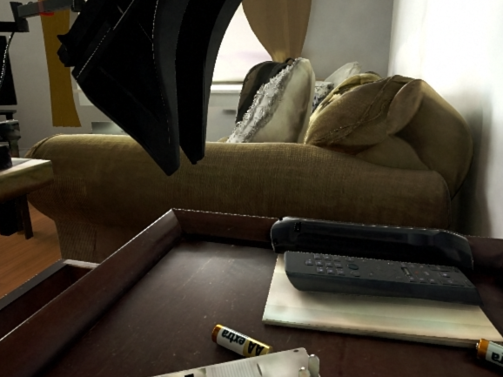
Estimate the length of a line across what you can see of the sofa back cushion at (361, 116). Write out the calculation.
Real span ≈ 12.5 cm
Opposite edges: (349, 91), (376, 145)
Span in pixels = sqrt((376 - 349)^2 + (145 - 91)^2) = 60 px
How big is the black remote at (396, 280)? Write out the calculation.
Real span ≈ 17.1 cm
Opposite edges: (284, 270), (475, 287)
Span in pixels = sqrt((475 - 284)^2 + (287 - 270)^2) = 192 px
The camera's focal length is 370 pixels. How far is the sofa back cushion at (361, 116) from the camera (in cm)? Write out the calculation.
Depth = focal length * real span / span in pixels = 370 * 12.5 / 60 = 77.1 cm
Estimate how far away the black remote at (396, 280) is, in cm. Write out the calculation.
Depth = focal length * real span / span in pixels = 370 * 17.1 / 192 = 33.0 cm
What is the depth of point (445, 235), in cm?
38.4
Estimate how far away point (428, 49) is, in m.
1.23
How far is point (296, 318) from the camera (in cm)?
31.7
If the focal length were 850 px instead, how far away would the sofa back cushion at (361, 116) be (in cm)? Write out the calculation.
Depth = focal length * real span / span in pixels = 850 * 12.5 / 60 = 177.1 cm
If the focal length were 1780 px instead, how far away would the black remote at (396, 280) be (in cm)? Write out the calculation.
Depth = focal length * real span / span in pixels = 1780 * 17.1 / 192 = 158.5 cm
